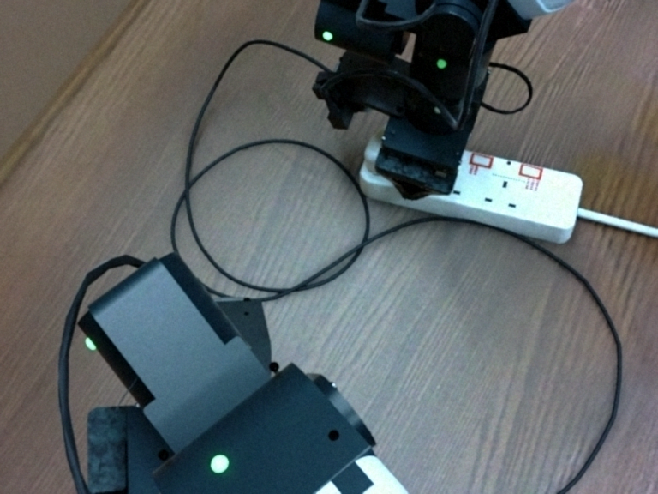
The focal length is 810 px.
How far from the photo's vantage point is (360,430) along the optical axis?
0.988 feet

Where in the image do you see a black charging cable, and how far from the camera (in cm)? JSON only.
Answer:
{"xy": [302, 285], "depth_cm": 74.8}

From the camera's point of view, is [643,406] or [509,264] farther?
[509,264]

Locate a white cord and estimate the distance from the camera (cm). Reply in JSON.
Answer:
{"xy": [629, 224], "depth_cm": 74.6}

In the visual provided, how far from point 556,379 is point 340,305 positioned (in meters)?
0.200

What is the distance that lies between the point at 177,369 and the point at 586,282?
488mm

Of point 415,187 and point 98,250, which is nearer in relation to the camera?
point 415,187

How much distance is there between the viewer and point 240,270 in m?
0.768

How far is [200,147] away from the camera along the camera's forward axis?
829mm

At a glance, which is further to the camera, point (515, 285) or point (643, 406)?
point (515, 285)

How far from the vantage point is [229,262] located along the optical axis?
773mm

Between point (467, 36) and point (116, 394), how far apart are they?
44.0 cm

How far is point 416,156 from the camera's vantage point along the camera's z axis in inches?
25.56

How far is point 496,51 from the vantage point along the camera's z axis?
85.1 centimetres

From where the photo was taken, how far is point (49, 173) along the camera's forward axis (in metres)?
0.831

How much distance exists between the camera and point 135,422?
446 mm

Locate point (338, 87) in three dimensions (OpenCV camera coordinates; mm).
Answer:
(8, -129, 655)

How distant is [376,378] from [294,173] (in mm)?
224

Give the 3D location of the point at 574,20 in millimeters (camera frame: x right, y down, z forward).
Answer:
(260, -240, 861)
